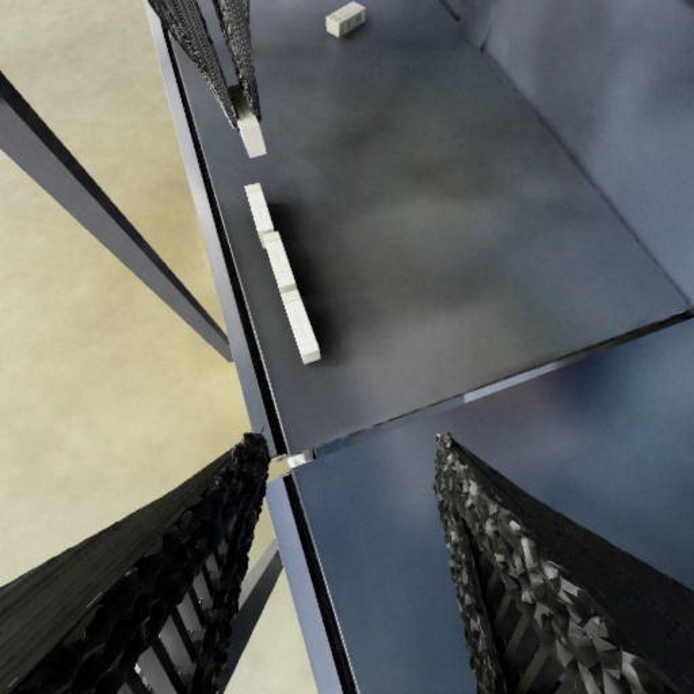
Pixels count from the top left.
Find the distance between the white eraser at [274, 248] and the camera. Estimated at 7.7 inches.
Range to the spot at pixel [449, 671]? Looks like 5.5 inches.
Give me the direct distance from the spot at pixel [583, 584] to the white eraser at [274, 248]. Straight line: 7.8 inches.
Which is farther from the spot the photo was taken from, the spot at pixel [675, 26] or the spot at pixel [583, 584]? My answer is the spot at pixel [675, 26].
